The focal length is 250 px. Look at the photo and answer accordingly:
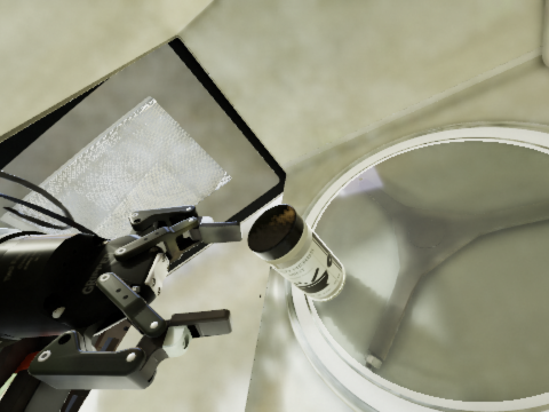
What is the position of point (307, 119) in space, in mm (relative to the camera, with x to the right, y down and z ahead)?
(49, -118, 332)

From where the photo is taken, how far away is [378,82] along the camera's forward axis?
28.0 centimetres

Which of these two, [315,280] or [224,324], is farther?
[315,280]

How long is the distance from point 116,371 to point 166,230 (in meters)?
0.108

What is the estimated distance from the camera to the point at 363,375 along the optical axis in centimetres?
16.5

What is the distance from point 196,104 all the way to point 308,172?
0.577ft

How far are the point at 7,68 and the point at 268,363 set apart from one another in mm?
230

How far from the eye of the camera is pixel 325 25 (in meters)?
0.253

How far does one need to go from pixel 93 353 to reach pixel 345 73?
328 millimetres

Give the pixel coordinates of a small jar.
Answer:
(313, 268)

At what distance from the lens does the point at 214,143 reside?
37.6 centimetres

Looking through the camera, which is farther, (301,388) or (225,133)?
(225,133)

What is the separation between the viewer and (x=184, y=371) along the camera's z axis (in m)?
0.342

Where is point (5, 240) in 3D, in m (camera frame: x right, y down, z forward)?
(-0.188, 0.025, 0.207)

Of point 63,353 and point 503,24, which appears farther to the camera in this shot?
point 503,24

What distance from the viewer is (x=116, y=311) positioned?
0.639 ft

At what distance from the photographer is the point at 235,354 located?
1.012ft

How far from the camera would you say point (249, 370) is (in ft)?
0.925
